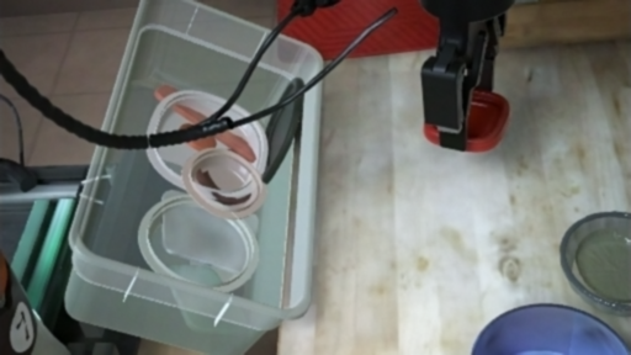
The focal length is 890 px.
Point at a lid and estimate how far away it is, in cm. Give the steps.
Location: (215, 247)
Opposite edges: (162, 224), (246, 249)
Span in pixels = √((246 − 162)² + (249 − 224)²) = 88 px
Physical span ≈ 8.1 cm
Depth = focal length × physical span / span in pixels = 890 × 8.1 / 88 = 81.9 cm
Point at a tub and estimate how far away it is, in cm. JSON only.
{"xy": [148, 221], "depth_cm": 80.2}
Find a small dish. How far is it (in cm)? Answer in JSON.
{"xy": [598, 238], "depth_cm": 71.9}
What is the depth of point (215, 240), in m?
0.822
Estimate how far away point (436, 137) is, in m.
0.728
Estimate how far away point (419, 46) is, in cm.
93.4
